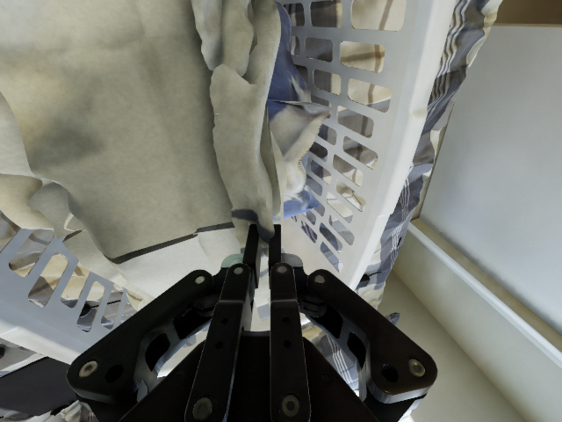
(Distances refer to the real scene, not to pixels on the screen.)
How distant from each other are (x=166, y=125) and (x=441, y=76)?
544mm

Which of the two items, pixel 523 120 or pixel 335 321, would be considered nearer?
pixel 335 321

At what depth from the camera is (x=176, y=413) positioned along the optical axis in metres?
0.073

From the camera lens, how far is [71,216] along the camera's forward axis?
0.176 m

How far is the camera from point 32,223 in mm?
171

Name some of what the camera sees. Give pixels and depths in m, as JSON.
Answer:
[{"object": "white laundry basket", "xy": [407, 122], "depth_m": 0.224}]

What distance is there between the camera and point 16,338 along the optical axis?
0.224m

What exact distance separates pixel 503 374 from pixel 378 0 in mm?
1597

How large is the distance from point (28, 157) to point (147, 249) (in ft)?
0.263

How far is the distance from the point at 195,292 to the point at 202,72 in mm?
114

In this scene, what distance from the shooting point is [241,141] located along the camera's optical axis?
13.4cm

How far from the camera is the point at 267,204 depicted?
149mm

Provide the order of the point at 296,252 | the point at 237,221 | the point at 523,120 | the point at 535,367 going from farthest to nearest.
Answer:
the point at 535,367, the point at 523,120, the point at 296,252, the point at 237,221

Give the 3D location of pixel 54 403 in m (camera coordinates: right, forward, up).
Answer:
(-0.710, 0.755, -0.605)

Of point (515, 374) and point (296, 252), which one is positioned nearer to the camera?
point (296, 252)

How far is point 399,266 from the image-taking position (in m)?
1.644

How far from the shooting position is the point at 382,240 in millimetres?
786

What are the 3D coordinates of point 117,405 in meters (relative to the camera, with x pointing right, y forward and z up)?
(-0.055, 0.080, -0.065)
